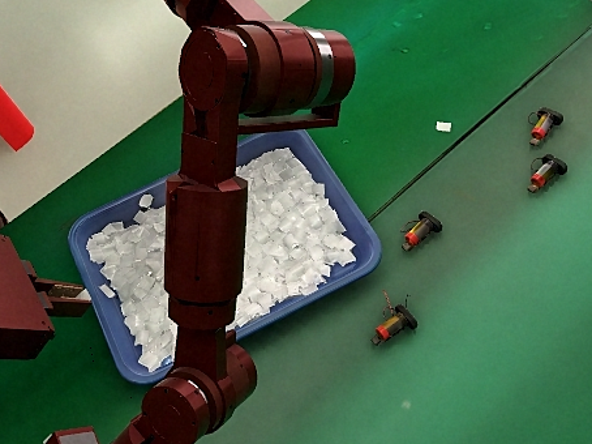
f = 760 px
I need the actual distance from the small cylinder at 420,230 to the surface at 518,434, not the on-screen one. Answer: 255 millimetres
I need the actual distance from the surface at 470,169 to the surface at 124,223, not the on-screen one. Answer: 456 millimetres
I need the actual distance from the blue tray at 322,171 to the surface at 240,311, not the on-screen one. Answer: 210 millimetres
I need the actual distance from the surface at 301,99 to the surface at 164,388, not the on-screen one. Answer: 260 millimetres
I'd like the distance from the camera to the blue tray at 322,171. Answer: 969 millimetres
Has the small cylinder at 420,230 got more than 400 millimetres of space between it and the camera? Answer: yes
